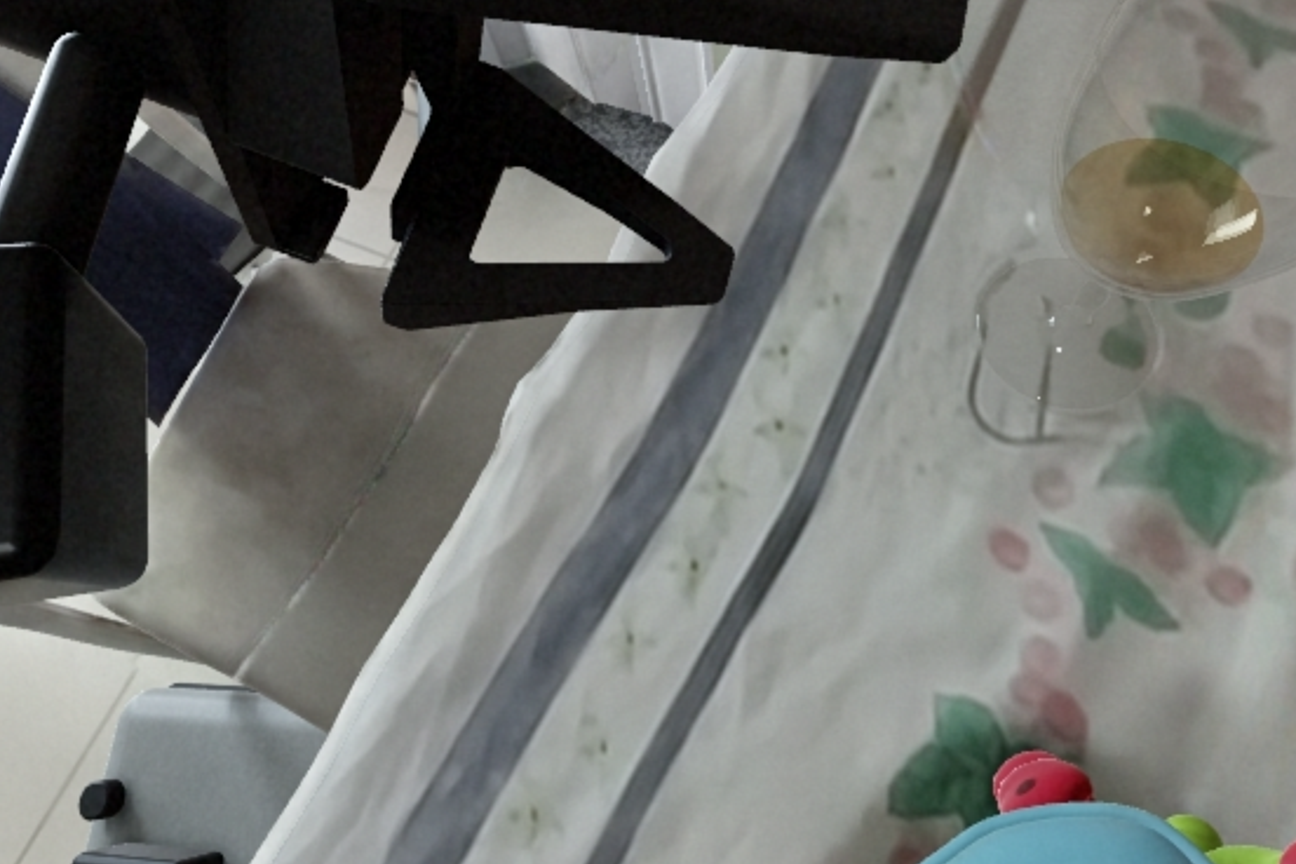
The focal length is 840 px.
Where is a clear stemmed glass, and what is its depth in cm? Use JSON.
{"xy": [1203, 71], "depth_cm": 27.1}
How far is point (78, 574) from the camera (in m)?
0.107
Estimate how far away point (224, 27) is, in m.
0.111
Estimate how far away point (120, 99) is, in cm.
13.2
